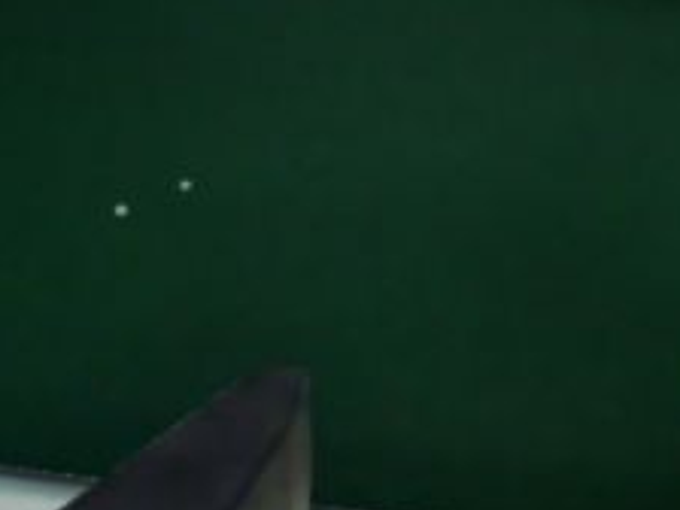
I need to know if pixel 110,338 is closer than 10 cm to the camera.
no
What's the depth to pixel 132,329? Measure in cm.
I'd estimate 20 cm.
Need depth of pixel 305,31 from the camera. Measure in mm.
Close to 204 mm.
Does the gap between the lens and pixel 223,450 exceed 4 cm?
yes
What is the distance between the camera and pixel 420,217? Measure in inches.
8 in.
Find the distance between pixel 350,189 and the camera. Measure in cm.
The depth is 20 cm.
